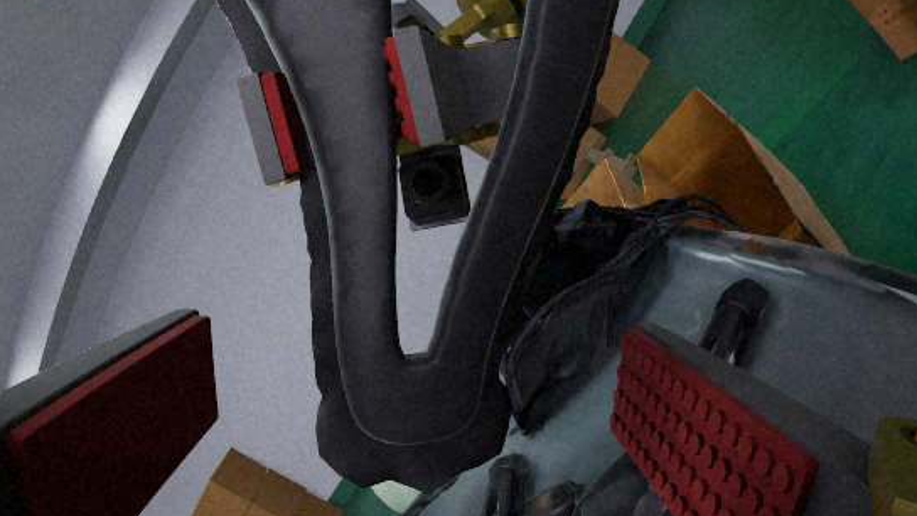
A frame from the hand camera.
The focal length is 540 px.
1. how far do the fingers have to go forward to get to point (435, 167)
about 0.107 m
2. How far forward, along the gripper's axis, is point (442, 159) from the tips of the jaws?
about 0.114 m
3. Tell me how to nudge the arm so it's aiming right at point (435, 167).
0.007 m right and 0.044 m up
